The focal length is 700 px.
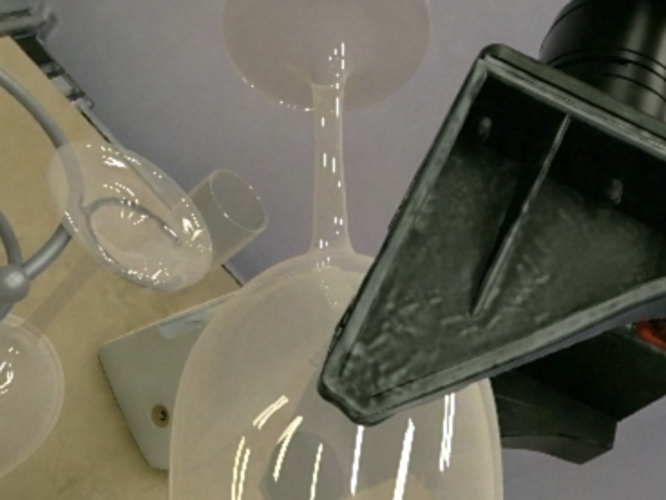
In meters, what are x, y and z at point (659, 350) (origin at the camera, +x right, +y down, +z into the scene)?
(0.097, 0.030, 0.206)

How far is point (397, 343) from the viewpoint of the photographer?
5.33 inches

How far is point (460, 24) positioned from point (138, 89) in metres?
0.344

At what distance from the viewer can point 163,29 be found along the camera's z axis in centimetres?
72.0

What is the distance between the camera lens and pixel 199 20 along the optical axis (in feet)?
2.320

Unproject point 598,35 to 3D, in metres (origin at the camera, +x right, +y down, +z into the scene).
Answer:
(0.089, -0.072, 0.238)

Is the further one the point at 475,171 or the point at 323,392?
the point at 475,171

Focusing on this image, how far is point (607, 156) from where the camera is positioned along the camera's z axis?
155mm

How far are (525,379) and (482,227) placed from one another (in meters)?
0.102

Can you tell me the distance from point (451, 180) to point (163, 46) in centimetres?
63.4

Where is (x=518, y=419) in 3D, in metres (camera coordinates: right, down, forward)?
(0.061, 0.056, 0.227)

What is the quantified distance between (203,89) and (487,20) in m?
0.294

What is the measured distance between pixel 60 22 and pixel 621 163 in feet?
2.368

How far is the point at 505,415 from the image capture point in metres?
0.227

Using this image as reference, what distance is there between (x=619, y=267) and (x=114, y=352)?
456 mm

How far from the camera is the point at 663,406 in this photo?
758 millimetres

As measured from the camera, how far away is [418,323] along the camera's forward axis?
13.8 centimetres

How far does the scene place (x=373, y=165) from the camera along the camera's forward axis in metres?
0.725

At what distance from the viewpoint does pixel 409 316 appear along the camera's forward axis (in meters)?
0.139
